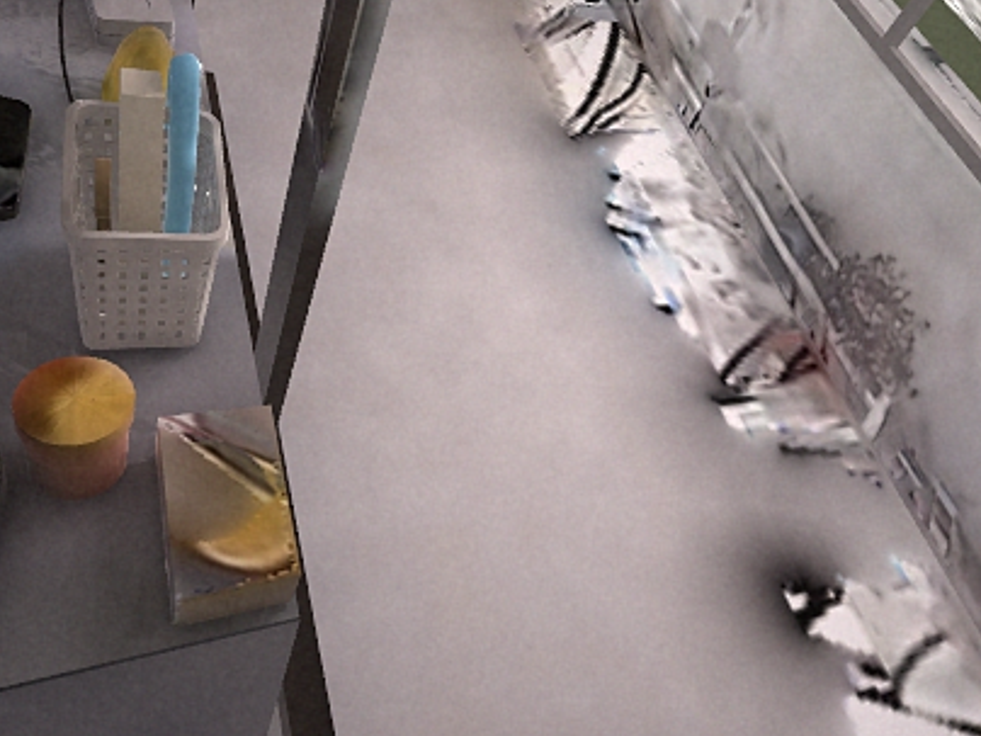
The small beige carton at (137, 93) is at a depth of 491 mm.
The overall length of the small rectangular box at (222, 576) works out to 116 mm.
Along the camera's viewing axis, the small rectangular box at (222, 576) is 462 mm out.
